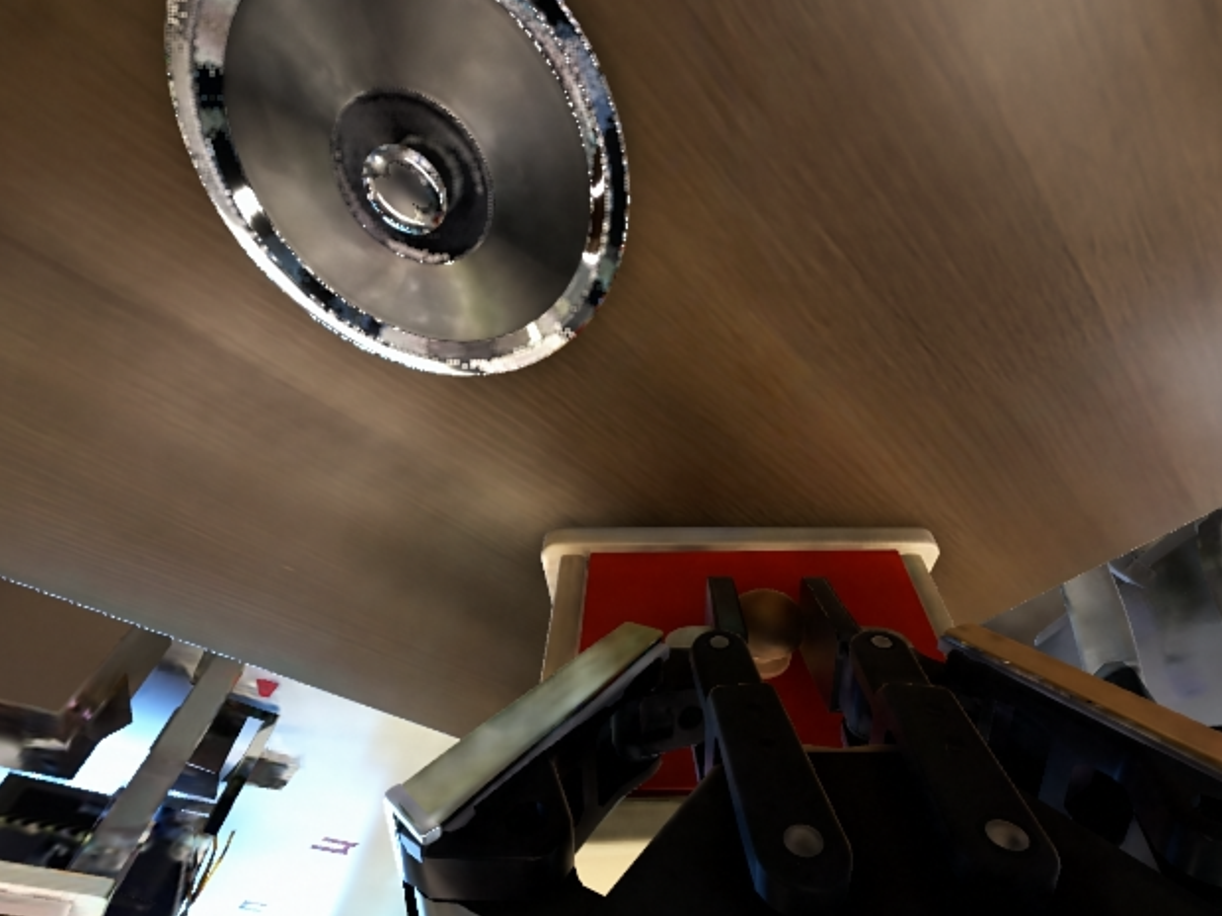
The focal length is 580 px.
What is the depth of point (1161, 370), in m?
0.177
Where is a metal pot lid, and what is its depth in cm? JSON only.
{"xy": [332, 103], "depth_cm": 12.4}
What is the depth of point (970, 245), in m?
0.151
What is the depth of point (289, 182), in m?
0.136
